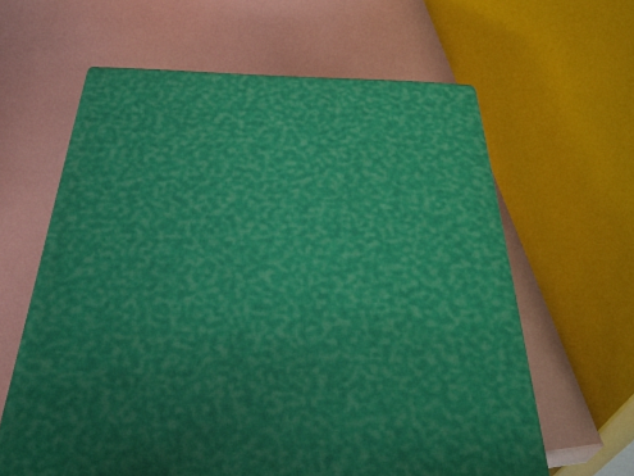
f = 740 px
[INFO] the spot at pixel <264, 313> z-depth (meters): 0.101
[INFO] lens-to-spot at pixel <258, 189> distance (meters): 0.113
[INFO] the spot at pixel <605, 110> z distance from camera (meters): 0.138
